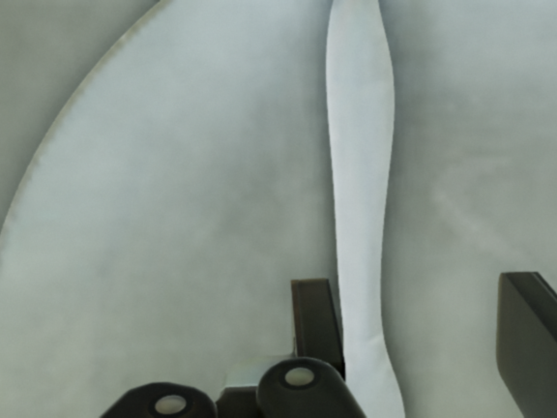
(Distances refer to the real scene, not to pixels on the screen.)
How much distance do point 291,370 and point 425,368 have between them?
92mm

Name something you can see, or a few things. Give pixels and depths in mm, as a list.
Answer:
- white plastic knife (359, 135): 171 mm

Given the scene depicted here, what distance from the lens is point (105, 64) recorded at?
0.155 meters

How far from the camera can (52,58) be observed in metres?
0.186

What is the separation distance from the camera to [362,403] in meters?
0.196

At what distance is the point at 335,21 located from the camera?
0.529 feet

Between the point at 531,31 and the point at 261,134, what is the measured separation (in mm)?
61

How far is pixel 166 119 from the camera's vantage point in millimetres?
171

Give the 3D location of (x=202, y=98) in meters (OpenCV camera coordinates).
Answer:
(-0.015, -0.022, 0.171)

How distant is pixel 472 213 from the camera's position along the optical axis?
19.4cm

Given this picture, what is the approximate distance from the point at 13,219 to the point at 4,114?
0.036 metres

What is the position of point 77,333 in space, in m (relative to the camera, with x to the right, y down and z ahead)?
(-0.044, 0.027, 0.184)

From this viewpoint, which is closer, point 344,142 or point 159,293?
point 344,142

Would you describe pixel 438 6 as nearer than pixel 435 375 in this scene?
Yes

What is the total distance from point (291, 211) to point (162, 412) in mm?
85

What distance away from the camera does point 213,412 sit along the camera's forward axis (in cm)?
11.4

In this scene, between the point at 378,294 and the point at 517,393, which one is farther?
the point at 378,294

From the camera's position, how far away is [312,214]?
192mm
